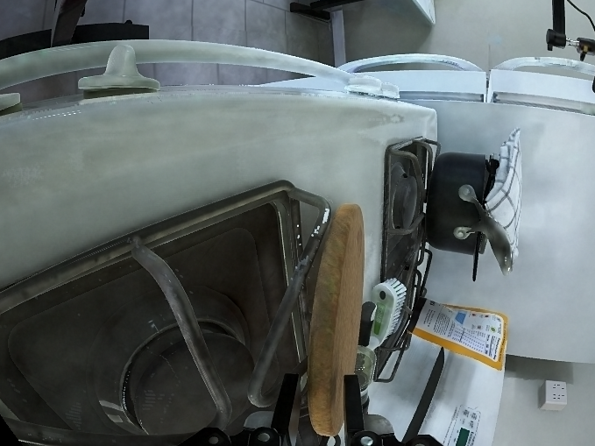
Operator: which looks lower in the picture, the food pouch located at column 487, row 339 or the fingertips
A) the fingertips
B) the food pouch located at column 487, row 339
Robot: A) the fingertips
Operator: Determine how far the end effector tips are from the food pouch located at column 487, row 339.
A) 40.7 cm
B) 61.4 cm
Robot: A) 40.7 cm
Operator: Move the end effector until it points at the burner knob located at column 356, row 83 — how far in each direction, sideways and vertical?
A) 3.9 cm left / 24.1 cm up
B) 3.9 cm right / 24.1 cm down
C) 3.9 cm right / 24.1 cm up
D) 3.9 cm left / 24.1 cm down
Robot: C) 3.9 cm right / 24.1 cm up
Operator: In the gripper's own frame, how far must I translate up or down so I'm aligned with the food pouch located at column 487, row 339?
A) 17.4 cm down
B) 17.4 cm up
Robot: A) 17.4 cm down
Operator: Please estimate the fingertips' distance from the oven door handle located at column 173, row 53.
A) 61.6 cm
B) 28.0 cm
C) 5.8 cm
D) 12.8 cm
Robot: B) 28.0 cm
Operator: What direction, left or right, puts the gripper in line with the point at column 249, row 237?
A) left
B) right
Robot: A) left
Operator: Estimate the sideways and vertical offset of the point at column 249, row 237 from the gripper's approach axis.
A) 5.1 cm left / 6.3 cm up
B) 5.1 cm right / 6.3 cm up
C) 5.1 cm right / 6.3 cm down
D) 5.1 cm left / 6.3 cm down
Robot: A) 5.1 cm left / 6.3 cm up
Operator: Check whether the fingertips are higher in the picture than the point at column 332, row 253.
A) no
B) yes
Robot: A) no
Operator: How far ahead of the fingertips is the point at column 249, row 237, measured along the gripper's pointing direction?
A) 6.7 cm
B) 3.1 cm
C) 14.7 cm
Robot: A) 6.7 cm
